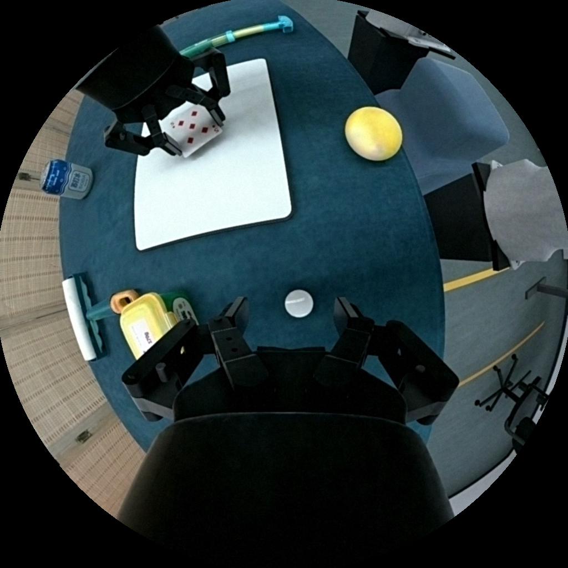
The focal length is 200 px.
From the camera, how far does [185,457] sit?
1.9 cm

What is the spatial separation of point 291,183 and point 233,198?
6.6cm

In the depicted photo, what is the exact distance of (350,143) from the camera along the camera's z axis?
0.165m

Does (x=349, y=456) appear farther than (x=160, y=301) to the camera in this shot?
No

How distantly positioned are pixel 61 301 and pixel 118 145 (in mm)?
816

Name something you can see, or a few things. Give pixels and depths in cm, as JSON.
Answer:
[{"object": "lint roller", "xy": [81, 309], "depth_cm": 22.3}, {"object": "yellow ball", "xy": [369, 131], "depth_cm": 13.7}, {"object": "card", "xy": [190, 121], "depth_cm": 17.8}, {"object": "white disc", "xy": [300, 305], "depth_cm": 20.7}]

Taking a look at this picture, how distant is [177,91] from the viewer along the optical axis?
95 mm

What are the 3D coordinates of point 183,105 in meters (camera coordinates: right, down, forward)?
(-0.153, -0.274, 0.188)

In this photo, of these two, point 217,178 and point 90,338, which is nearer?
point 217,178

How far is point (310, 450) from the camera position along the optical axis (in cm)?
1.9

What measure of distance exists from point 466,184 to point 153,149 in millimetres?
484

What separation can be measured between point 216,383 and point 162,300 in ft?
0.463

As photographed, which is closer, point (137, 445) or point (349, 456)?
point (349, 456)

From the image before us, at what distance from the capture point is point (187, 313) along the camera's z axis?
0.677 ft

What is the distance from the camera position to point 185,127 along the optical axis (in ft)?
0.591

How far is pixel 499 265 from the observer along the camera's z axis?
17.4 cm

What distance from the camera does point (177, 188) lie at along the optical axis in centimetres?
20.7

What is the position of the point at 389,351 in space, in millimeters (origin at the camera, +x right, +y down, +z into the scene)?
(60, 39, 99)
